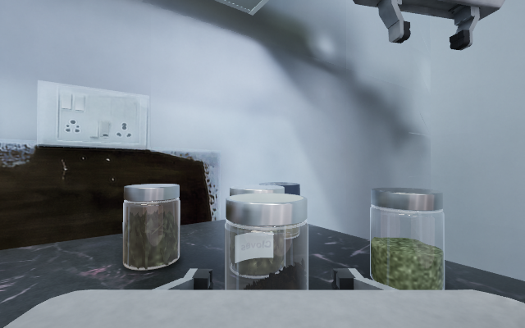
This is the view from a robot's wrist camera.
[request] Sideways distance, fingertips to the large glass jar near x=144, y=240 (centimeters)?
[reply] 16.9 cm to the left or so.
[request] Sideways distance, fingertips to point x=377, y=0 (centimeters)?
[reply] 12.6 cm to the right or so.
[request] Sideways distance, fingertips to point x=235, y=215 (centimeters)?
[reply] 2.9 cm to the left or so.
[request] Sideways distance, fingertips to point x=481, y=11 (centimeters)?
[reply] 26.9 cm to the right or so.
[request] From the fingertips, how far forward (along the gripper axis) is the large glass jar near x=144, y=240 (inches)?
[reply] Close to 7.3 in.
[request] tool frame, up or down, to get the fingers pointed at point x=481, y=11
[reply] The gripper should go up.
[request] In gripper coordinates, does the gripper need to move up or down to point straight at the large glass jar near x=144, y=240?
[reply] Move down.
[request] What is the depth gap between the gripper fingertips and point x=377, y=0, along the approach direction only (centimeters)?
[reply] It's 12.3 cm.
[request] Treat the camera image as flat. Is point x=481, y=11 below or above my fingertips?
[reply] Point x=481, y=11 appears above the fingertips in the camera image.
